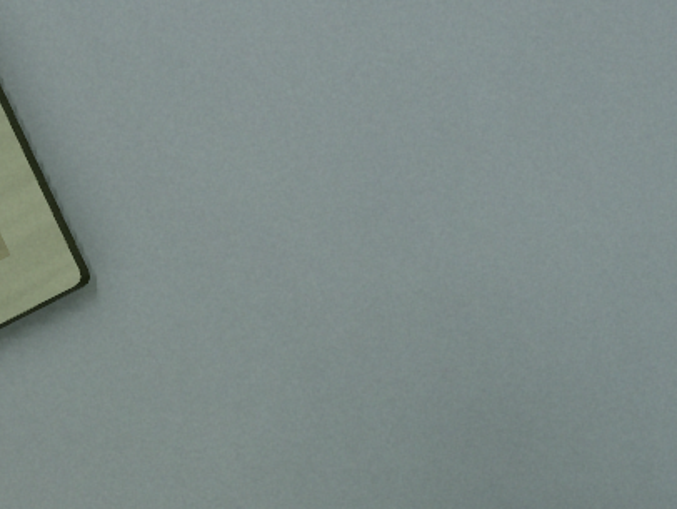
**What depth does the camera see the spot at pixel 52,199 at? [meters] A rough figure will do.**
Estimated at 0.15m.

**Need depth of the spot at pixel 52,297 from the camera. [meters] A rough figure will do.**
0.15m.

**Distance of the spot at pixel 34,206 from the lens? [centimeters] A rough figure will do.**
About 15cm.

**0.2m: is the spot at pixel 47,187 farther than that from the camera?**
no

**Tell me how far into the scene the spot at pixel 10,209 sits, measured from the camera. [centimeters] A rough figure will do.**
Approximately 15cm.

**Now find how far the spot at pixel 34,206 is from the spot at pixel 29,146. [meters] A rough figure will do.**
0.01m

